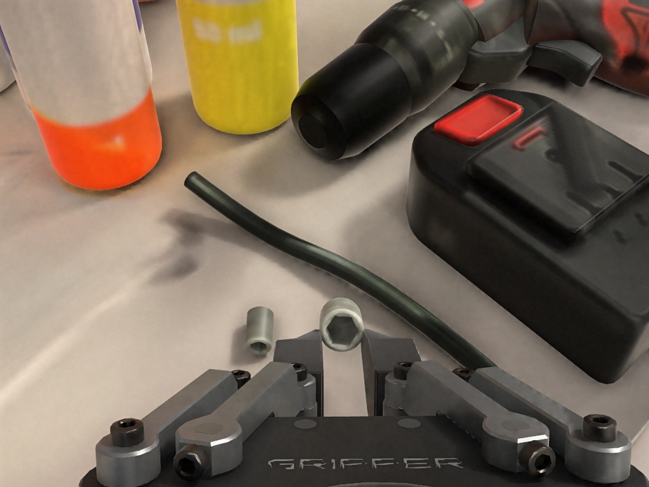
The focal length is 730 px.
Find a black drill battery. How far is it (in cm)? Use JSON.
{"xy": [584, 231], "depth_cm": 23.7}
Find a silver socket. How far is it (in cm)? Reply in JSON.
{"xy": [342, 318], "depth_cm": 23.0}
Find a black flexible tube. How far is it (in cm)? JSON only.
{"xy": [288, 244], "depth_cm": 27.7}
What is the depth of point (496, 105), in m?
0.284
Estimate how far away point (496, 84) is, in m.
0.359
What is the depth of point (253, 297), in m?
0.269
